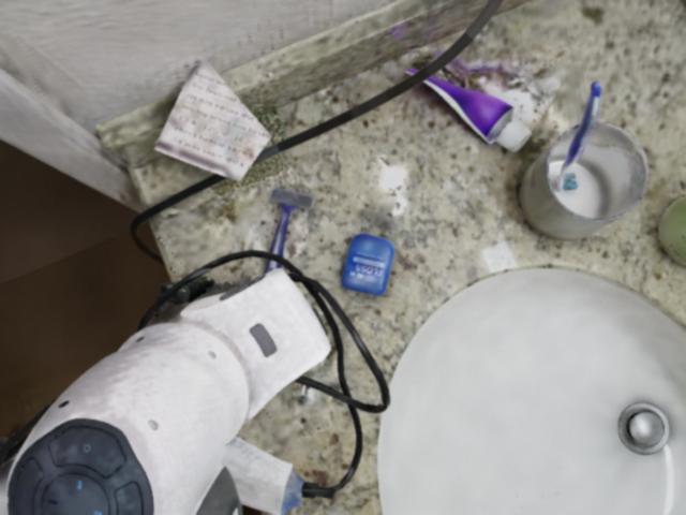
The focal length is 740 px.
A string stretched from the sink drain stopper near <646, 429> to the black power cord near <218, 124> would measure 558 millimetres.
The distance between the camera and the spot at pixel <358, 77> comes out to 710 millimetres.
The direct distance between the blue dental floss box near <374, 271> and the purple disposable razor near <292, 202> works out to 102 millimetres.
